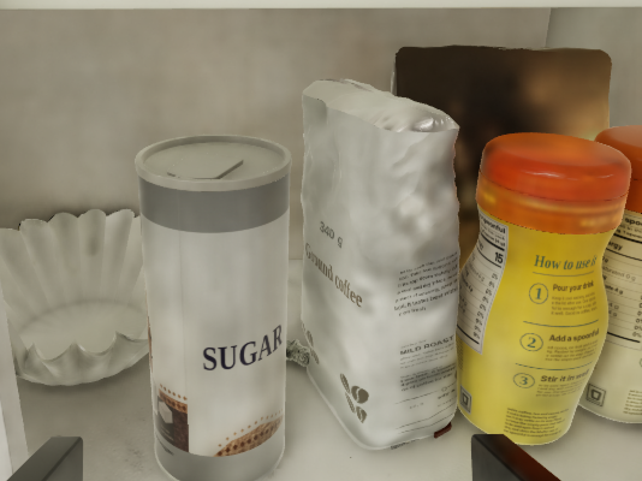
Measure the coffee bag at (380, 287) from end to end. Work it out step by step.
True size ≈ 20.6 cm
Opposite edges: (379, 90), (382, 448)
Size in pixels = √((382 - 379)² + (448 - 90)²) = 358 px
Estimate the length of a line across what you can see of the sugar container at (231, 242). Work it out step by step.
True size ≈ 7.3 cm
Opposite edges: (146, 314), (287, 314)
Size in pixels = 287 - 146 = 141 px
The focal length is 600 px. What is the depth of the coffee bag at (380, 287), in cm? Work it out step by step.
Distance = focal length · true size / size in pixels = 600 · 20.6 / 358 = 34.5 cm
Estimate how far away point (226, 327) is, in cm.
29.1
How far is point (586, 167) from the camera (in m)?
0.30
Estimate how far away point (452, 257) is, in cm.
33.1
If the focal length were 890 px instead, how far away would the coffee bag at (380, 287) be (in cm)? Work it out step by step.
Distance = focal length · true size / size in pixels = 890 · 20.6 / 358 = 51.2 cm
